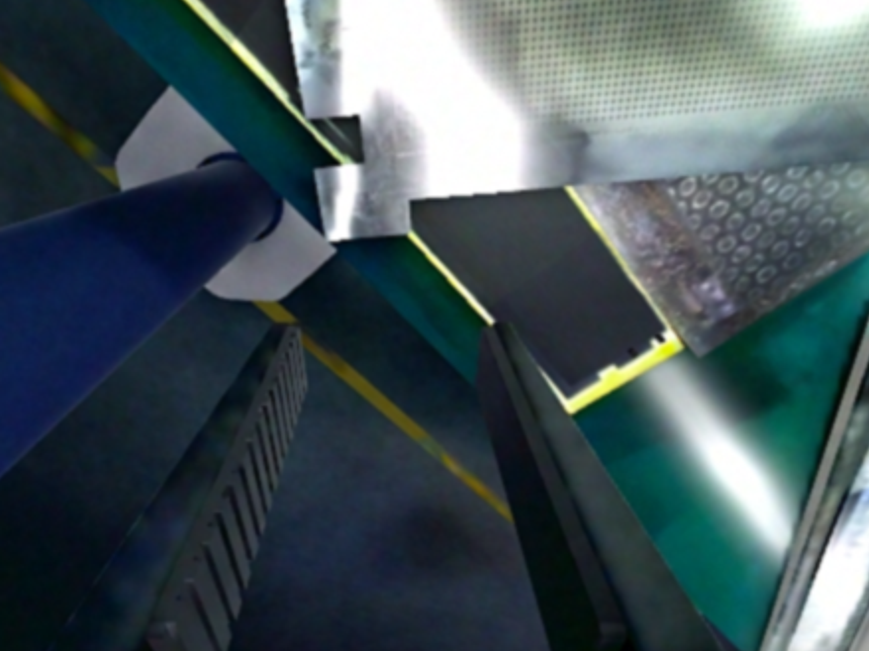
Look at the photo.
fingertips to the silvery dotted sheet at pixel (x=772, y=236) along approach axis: 73 millimeters
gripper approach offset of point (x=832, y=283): 75 millimeters
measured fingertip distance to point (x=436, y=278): 79 millimeters
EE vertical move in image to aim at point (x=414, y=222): Up
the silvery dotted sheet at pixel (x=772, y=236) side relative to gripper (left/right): Right
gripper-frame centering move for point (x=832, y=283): 212 millimeters to the right; 16 millimeters down
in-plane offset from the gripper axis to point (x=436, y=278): 21 millimeters to the right; 13 millimeters down
